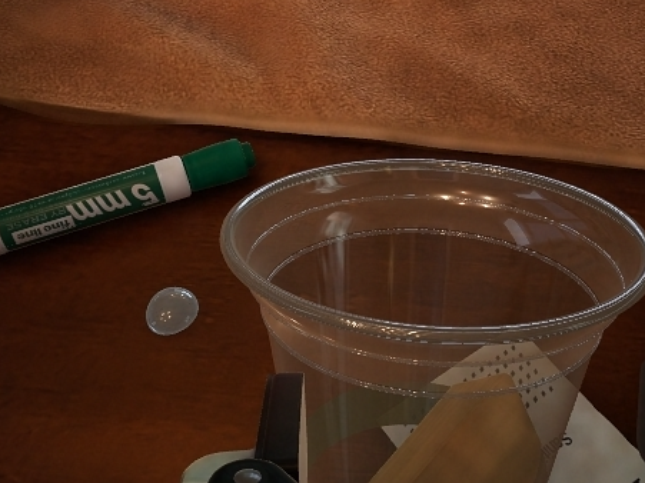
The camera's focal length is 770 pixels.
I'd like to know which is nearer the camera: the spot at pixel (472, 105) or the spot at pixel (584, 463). spot at pixel (584, 463)
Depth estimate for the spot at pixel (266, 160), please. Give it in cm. 33.4
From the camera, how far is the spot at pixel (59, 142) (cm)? 34.5
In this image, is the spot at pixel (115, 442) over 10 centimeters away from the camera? Yes.
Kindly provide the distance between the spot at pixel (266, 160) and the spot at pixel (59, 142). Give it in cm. 9.4
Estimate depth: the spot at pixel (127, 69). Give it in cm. 36.0
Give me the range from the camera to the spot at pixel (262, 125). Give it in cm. 34.2
